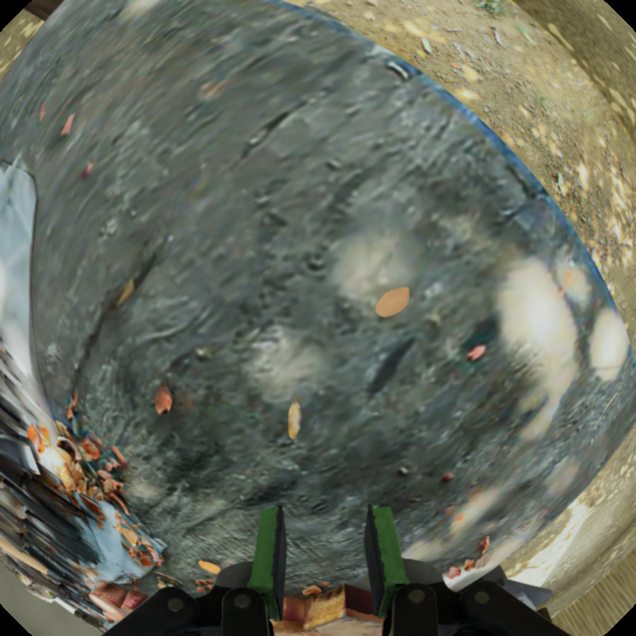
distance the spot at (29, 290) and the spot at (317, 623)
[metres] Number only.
0.349

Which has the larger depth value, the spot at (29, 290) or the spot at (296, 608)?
spot at (296, 608)

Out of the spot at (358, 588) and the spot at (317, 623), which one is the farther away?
spot at (358, 588)

